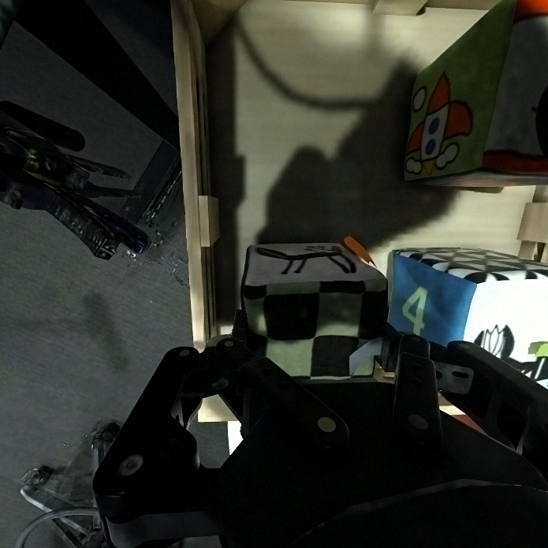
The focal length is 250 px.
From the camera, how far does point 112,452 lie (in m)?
0.064

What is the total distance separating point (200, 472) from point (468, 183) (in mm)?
218

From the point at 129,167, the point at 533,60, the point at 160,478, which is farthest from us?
the point at 129,167

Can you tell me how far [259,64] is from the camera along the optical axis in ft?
0.580

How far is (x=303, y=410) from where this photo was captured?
0.074 m

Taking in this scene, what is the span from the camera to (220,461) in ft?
3.928

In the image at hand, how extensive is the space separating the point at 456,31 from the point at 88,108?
3.337 feet

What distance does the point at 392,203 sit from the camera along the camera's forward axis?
0.689ft

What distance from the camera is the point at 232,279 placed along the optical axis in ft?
0.705

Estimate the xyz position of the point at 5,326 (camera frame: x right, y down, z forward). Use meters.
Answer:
(-1.044, 0.203, 0.953)

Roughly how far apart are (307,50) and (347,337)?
194mm

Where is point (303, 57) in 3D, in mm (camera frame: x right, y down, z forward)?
(21, -152, 178)

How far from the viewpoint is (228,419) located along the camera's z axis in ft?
0.628

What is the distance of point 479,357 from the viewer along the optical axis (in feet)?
0.355

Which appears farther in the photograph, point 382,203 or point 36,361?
point 36,361

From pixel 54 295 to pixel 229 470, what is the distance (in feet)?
3.950

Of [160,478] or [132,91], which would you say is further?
[132,91]
